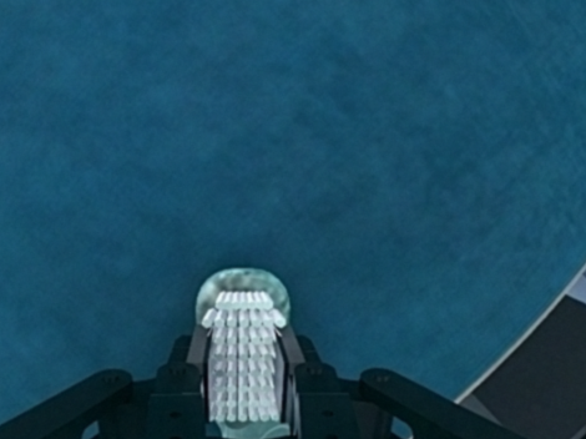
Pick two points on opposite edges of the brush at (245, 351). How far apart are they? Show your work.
Physical span ≈ 5.7 cm
Opposite edges: (240, 268), (250, 420)
Span in the image = √((250 − 240)² + (420 − 268)²) = 152 px
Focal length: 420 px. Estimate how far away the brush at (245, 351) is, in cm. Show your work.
Distance = focal length × physical span / span in the image = 420 × 5.7 / 152 = 15.8 cm
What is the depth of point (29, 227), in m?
0.175
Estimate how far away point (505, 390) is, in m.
0.293
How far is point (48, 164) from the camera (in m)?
0.169
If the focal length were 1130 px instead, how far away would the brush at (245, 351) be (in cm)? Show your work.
Distance = focal length × physical span / span in the image = 1130 × 5.7 / 152 = 42.4 cm
